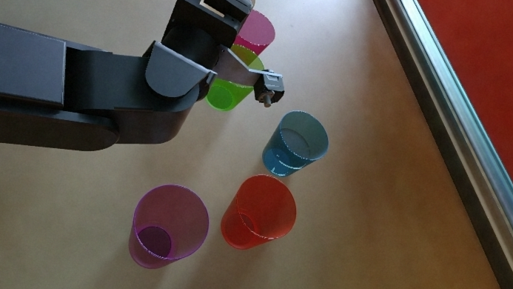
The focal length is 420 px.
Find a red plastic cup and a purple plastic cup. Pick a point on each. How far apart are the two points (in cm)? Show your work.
Red plastic cup: at (269, 204), depth ≈ 54.2 cm
Purple plastic cup: at (156, 226), depth ≈ 50.0 cm
Offset across the image ≈ 13.4 cm
Depth offset = 54.2 - 50.0 = 4.2 cm
Distance = √(offset across the image² + depth offset²) = √(13.4² + 4.2²) = 14.0 cm
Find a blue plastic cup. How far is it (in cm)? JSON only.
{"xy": [292, 154], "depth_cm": 55.4}
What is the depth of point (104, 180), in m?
0.503
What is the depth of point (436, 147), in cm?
84.2
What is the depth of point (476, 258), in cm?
71.9
